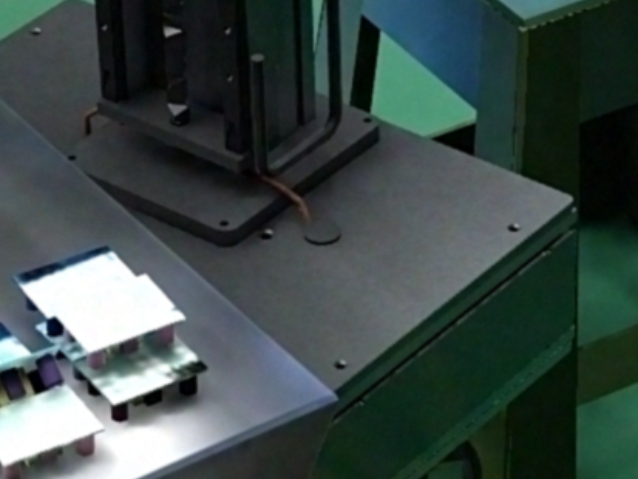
What is the depth value of the circuit board @ x=8, y=388? No need to be exact.
1.7 metres
Which is at less depth: the spot at x=590, y=152 or the spot at x=467, y=455?
the spot at x=467, y=455
Which of the spot at x=352, y=251 and the spot at x=136, y=249 is at the front, depth-wise?
the spot at x=136, y=249
Tell me how far it is between the spot at x=590, y=152 and the circuit board @ x=8, y=388. No need to be exact.
1.6 metres
From the camera, how far is the spot at x=280, y=71? No need to be exact.
2.6 metres
What's the depth of the spot at x=561, y=291 in this frame? No need to be exact.
2.6 metres
what depth is the spot at x=87, y=139 at
No need to be exact.
2.7 metres
